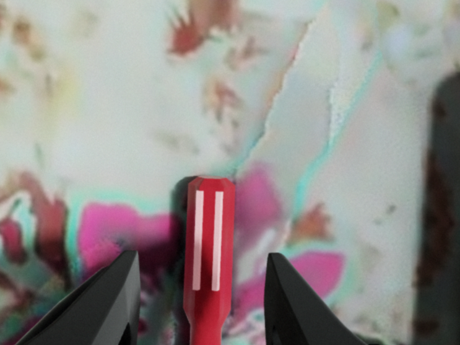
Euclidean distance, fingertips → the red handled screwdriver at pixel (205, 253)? about 0.023 metres
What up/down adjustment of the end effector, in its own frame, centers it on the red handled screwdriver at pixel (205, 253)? 0.012 metres down
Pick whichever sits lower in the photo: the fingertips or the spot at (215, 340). the spot at (215, 340)
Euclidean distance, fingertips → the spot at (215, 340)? about 0.036 metres
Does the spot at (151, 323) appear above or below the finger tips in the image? below
